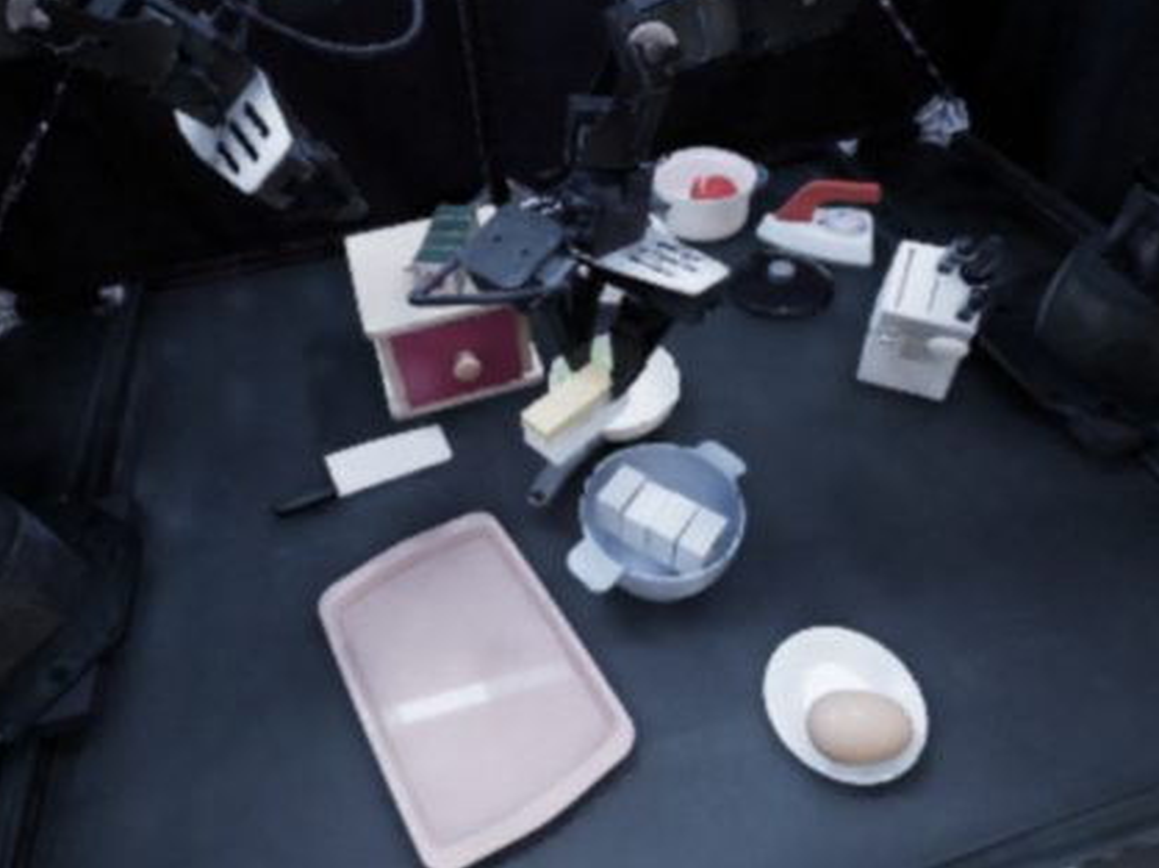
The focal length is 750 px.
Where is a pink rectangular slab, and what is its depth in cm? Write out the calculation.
Location: (483, 711)
Edge pixels: (396, 546), (543, 823)
Span in the image = sqrt((543 - 396)^2 + (823 - 546)^2) = 314 px
Physical span ≈ 22.1 cm
Distance from the camera = focal length * physical span / span in the image = 750 * 22.1 / 314 = 52.8 cm
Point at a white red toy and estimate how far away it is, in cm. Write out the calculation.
Location: (805, 220)
Edge pixels: (772, 213), (873, 226)
Span in the image = sqrt((873 - 772)^2 + (226 - 213)^2) = 102 px
Physical span ≈ 10.8 cm
Distance from the camera = focal length * physical span / span in the image = 750 * 10.8 / 102 = 79.4 cm
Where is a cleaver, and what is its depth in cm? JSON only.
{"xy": [361, 470], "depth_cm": 65.3}
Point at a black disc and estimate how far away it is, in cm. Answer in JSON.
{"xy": [769, 298], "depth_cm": 76.4}
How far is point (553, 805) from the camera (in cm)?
45.1
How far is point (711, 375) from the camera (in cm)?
71.1
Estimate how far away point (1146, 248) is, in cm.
59.3
